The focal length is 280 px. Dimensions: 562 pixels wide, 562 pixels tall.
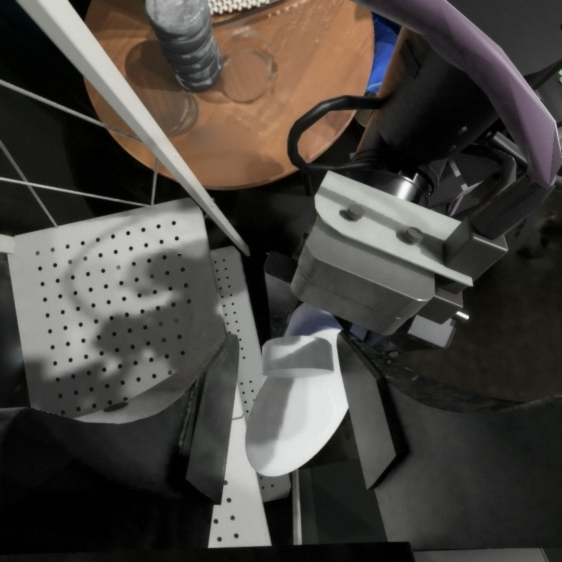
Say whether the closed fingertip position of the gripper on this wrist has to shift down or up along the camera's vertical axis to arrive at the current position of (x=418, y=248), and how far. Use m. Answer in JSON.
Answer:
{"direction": "up", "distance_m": 0.035}

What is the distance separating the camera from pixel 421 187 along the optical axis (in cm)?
16.6

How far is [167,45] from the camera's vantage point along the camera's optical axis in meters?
0.398

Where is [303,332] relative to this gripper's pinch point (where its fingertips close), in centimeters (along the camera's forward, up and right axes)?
(5.3, -1.1, 1.3)

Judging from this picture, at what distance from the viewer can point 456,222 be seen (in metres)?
0.106

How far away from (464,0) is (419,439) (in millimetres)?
136

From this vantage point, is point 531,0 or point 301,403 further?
point 301,403

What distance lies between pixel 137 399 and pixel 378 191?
4.16 inches

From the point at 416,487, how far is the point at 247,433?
13.1 centimetres

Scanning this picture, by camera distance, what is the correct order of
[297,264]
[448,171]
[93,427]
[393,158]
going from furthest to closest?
[448,171] → [393,158] → [297,264] → [93,427]

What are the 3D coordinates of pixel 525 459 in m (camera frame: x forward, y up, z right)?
(0.035, -0.022, 0.031)

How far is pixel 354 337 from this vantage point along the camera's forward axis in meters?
0.124

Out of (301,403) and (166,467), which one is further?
(301,403)

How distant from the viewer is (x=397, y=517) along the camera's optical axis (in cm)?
8.4

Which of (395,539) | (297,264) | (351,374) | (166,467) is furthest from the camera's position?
(297,264)

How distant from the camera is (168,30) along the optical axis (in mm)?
376

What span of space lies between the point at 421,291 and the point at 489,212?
2.7cm

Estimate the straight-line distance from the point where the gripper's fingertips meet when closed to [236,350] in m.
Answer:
0.026

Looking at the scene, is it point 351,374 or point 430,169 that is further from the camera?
point 430,169

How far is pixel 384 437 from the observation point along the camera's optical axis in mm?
80

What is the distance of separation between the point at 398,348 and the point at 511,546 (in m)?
0.135

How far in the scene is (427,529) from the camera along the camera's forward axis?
6.5 centimetres

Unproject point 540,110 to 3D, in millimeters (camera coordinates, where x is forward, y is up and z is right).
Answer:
(60, 36, 55)

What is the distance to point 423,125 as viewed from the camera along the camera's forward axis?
0.124 meters

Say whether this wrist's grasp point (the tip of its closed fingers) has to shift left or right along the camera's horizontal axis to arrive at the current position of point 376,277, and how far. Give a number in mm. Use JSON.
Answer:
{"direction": "right", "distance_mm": 26}

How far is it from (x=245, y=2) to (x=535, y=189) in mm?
589

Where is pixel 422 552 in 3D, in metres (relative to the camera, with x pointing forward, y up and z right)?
(0.058, -0.056, 0.029)
